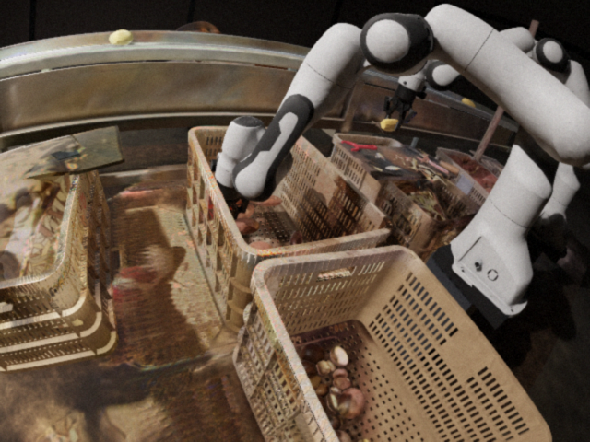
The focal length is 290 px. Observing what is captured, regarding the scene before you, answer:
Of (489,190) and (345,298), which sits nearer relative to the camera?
(345,298)

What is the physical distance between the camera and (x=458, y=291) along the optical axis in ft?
1.70

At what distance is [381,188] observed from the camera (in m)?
0.86

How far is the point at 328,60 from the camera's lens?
46.9cm

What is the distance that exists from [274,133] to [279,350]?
15.04 inches

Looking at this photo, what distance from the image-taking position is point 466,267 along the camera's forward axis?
1.649ft

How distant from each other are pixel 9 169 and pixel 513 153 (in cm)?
105.6

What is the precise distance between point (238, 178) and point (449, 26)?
0.49 metres

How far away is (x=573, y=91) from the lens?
540mm

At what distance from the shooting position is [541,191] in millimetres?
377

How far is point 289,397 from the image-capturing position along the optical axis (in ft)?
1.18

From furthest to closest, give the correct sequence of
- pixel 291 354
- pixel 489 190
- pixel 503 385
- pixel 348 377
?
pixel 489 190
pixel 348 377
pixel 503 385
pixel 291 354

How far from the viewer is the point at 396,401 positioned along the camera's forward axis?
0.55 metres

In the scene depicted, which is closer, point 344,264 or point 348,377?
point 344,264

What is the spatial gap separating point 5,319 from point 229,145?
0.59m

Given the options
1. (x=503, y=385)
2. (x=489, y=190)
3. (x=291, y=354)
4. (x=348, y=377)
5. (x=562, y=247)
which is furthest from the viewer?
(x=489, y=190)

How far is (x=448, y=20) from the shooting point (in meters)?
0.34

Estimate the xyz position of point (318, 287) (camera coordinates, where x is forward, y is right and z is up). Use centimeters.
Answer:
(53.9, 4.4, -12.6)

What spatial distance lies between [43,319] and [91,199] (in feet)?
1.09

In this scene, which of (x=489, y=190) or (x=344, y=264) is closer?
(x=344, y=264)

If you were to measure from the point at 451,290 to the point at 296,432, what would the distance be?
40.9 cm

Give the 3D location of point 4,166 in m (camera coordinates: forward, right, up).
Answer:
(0.444, -0.699, 0.132)

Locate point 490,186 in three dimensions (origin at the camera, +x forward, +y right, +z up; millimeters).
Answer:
(1121, 894, 158)
